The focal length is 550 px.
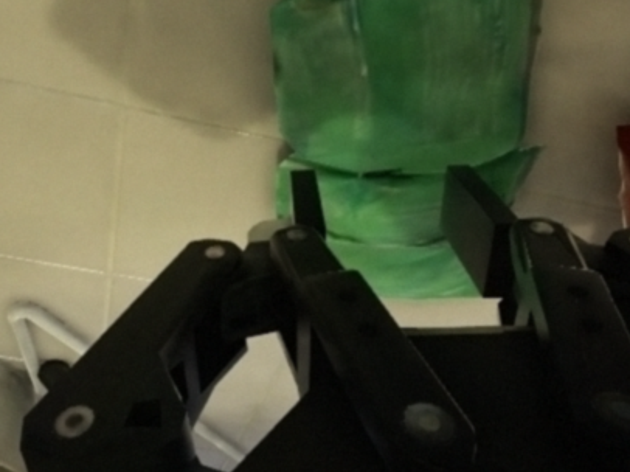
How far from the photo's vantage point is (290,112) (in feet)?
0.557

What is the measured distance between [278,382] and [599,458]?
0.304m

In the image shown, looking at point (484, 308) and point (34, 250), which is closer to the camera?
point (34, 250)

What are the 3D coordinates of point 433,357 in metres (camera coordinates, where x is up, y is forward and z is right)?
(-0.020, 0.096, 0.019)

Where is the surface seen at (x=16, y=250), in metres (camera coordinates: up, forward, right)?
(-0.007, 0.254, -0.145)

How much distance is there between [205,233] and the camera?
248mm

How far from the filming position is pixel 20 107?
0.189 meters

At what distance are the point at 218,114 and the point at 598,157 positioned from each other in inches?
5.73

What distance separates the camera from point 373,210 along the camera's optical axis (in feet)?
0.709

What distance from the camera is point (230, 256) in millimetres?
116

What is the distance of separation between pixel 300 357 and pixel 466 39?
0.105 meters

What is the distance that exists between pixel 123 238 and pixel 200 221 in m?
0.040

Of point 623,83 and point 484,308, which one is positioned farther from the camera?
point 484,308

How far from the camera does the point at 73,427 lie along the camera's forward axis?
7.7 centimetres

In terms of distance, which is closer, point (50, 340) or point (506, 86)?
point (506, 86)

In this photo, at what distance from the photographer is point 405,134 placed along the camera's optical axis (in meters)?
0.188

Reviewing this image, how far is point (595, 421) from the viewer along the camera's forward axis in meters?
0.076
